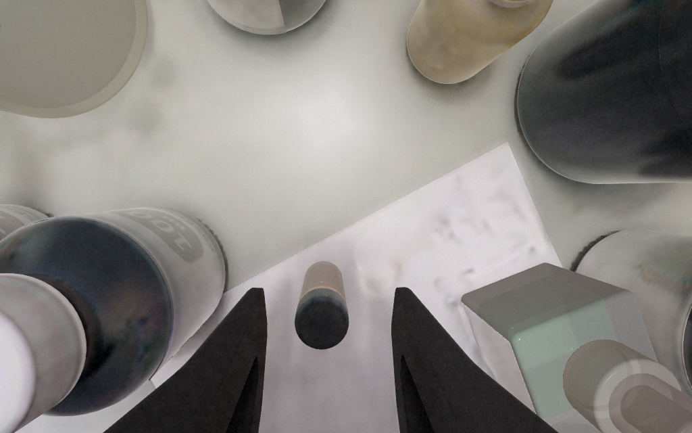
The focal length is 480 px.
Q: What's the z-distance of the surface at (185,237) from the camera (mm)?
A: roughly 146 mm
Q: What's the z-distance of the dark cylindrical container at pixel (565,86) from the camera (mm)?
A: roughly 141 mm
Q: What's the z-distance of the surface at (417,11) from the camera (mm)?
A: roughly 155 mm
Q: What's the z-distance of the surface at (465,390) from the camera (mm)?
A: roughly 68 mm
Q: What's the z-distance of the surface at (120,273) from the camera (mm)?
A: roughly 107 mm
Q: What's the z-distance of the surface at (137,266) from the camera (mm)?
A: roughly 110 mm
